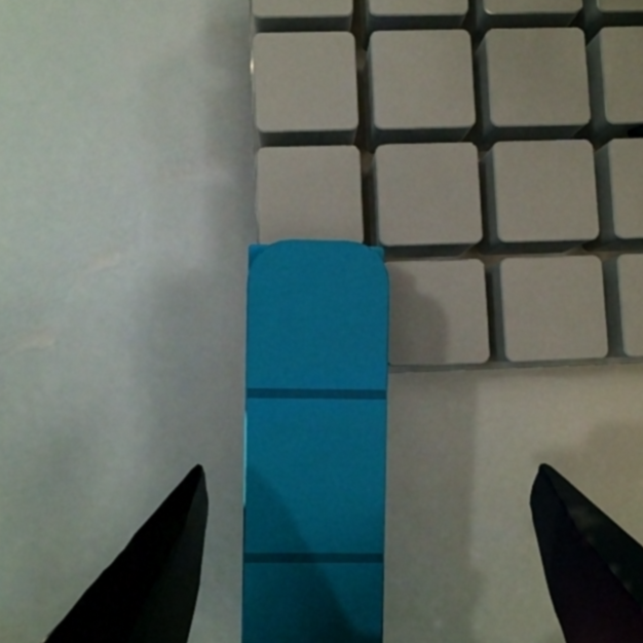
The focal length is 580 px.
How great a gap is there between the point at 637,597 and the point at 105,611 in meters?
0.066

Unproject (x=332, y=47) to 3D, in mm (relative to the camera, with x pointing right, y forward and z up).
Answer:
(3, 158, 75)

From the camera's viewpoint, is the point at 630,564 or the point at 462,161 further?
the point at 462,161

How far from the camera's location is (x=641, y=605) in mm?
72

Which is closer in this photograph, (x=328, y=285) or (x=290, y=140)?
(x=328, y=285)

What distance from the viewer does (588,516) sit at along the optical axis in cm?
8.7

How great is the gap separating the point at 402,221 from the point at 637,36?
0.278ft

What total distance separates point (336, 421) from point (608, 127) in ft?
0.386

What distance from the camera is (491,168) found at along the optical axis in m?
0.159

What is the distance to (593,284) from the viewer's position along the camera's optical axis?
0.156 metres

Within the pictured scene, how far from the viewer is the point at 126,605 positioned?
0.237ft

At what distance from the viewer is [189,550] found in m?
0.088

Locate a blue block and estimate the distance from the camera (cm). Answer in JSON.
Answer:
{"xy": [297, 462], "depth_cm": 11.3}

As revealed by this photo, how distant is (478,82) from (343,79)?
4.1 cm

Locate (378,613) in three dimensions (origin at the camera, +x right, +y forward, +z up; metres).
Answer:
(0.011, 0.114, -0.057)

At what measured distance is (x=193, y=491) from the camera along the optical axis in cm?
9.2

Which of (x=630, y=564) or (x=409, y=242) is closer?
(x=630, y=564)

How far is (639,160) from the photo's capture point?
0.520 ft
